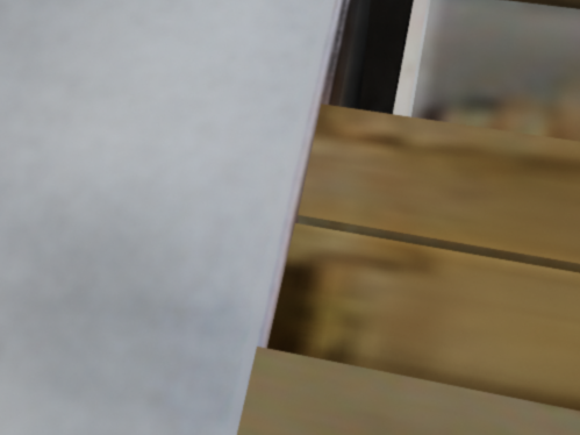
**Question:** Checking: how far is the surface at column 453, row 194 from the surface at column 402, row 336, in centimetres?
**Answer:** Around 3.6 cm, point to point.

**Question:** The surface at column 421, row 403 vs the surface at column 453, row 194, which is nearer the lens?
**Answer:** The nearer one is the surface at column 421, row 403.

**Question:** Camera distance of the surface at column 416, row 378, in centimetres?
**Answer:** It's 13.2 cm away.

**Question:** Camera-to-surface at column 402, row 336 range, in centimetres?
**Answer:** It's 14.2 cm away.

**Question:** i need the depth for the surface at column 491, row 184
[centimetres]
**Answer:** 15.5 cm from the camera.

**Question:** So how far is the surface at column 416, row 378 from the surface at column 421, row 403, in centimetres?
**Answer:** Just about 0.5 cm.

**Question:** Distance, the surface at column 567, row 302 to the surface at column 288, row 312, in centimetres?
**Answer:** 5.9 cm

